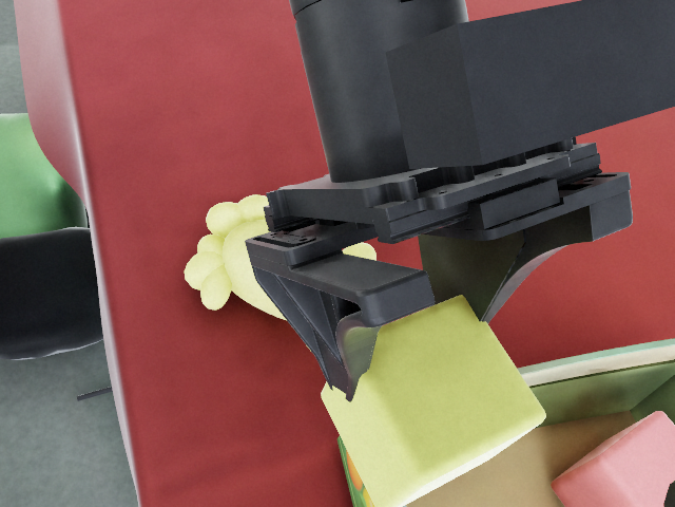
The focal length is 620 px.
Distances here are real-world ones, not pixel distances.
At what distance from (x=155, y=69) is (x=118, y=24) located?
66 millimetres

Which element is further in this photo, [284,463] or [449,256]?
[284,463]

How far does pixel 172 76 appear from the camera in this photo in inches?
21.29

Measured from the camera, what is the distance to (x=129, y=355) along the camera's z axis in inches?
15.44

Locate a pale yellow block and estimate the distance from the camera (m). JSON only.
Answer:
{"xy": [418, 393], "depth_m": 0.233}

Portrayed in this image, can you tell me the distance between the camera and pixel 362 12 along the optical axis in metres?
0.18

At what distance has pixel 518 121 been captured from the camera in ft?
0.38

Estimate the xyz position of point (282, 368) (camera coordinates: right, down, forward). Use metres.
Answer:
(-0.036, 0.075, 0.409)

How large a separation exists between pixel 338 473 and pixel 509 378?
17.2cm

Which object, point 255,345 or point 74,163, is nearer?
point 255,345

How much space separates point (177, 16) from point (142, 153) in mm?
178

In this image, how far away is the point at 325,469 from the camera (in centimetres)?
37.7

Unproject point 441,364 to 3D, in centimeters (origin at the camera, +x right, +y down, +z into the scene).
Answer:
(4.0, 4.3, 24.2)

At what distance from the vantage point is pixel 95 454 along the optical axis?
3.502ft

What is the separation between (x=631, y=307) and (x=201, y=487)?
0.36 metres

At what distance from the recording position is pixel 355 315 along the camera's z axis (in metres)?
0.17

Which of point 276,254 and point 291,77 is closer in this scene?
point 276,254

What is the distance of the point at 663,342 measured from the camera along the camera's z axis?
38.9 centimetres
